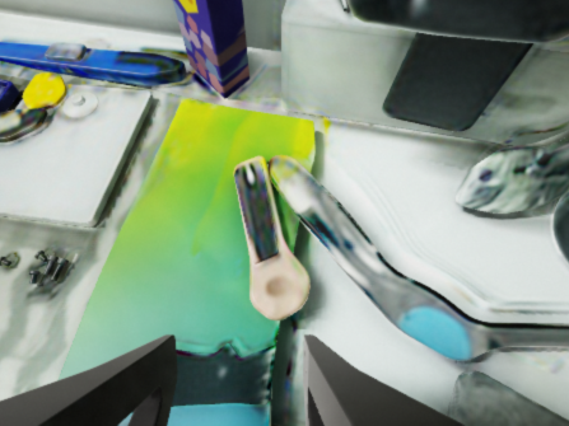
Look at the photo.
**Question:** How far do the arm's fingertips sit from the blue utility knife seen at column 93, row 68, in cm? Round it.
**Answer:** roughly 18 cm

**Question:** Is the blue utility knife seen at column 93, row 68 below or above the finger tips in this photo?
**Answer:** The blue utility knife seen at column 93, row 68 appears above the finger tips in the photo.

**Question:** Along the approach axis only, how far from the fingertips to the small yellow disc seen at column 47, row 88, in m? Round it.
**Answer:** The small yellow disc seen at column 47, row 88: 0.11 m.

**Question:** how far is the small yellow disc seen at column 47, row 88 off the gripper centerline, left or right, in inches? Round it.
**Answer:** Close to 4 in to the left.

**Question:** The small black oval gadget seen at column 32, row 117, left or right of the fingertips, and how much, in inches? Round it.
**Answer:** Roughly 4 in to the left for the small black oval gadget seen at column 32, row 117.

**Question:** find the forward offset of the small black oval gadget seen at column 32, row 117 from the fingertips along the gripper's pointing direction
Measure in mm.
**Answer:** 97 mm from the fingertips.

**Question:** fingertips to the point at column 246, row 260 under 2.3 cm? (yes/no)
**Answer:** no

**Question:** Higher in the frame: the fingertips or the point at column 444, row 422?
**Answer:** In the frame, the fingertips appear higher than the point at column 444, row 422.

